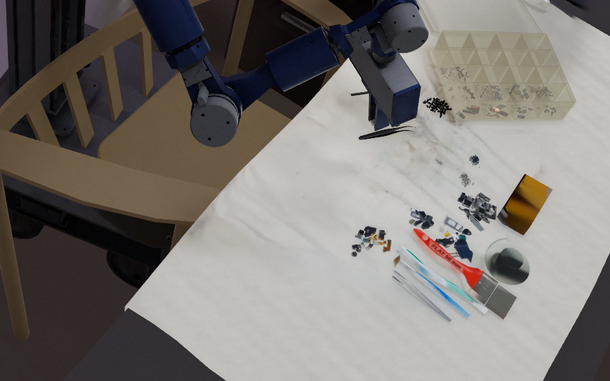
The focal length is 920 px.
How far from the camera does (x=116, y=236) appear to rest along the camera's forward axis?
204.8 centimetres

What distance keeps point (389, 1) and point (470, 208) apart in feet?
1.690

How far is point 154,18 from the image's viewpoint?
1.189m

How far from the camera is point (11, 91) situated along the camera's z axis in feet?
6.819

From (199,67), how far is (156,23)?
82 mm

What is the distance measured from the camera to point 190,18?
1.203m

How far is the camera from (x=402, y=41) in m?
1.241

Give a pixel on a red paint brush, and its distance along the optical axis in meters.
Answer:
(480, 288), 1.524 meters

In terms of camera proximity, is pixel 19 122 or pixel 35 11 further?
pixel 19 122

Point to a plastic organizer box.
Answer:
(494, 83)

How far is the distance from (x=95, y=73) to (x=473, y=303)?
113.2 centimetres

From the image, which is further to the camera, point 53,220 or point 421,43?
point 53,220

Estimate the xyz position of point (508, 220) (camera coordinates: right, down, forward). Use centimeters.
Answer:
(35.9, 5.3, 161.9)

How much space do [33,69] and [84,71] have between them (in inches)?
5.36

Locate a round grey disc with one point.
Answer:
(500, 256)

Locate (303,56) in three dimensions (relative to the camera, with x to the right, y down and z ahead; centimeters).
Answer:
(-0.2, -18.4, 126.5)

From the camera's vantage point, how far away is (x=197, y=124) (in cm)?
122.0

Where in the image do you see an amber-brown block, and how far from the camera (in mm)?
(523, 206), 1630 mm

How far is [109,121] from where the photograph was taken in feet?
6.965

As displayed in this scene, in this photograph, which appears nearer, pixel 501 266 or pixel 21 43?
pixel 501 266

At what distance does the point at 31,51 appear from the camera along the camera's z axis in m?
1.954
